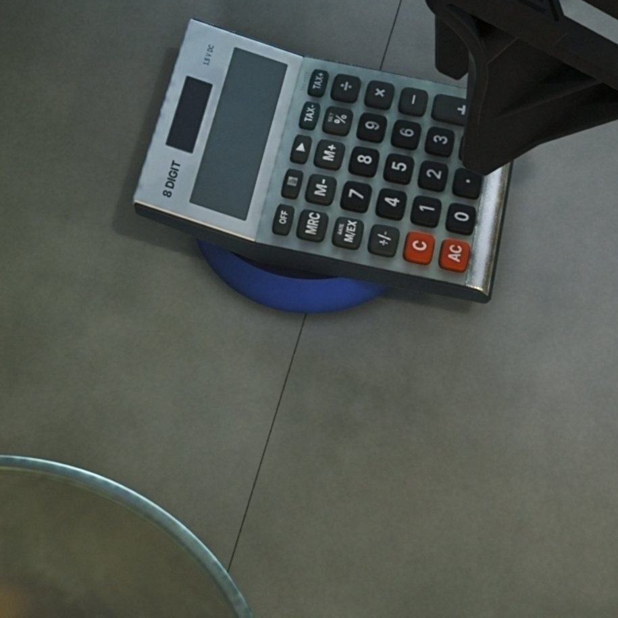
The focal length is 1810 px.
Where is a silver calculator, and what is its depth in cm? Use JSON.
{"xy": [405, 188], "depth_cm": 71.9}
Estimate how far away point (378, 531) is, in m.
0.675
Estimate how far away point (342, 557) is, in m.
0.668
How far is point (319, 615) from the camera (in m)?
0.654
